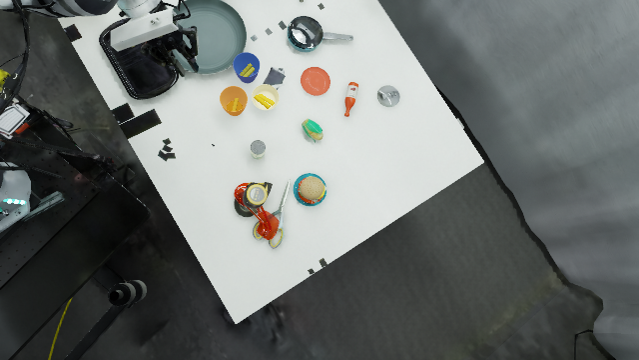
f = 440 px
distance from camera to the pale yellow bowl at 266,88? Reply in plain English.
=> The pale yellow bowl at 266,88 sits about 1.32 m away.
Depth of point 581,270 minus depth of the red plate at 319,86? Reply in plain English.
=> My estimate is 0.62 m.
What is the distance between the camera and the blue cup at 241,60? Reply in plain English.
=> Depth: 1.30 m.
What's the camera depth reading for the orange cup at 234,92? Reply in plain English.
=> 1.28 m, roughly.
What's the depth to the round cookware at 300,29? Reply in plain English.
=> Estimated at 1.36 m.
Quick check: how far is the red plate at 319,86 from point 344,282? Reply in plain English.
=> About 1.02 m apart.
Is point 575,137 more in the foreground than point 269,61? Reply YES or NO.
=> NO
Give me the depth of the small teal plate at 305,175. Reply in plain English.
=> The small teal plate at 305,175 sits about 1.31 m away.
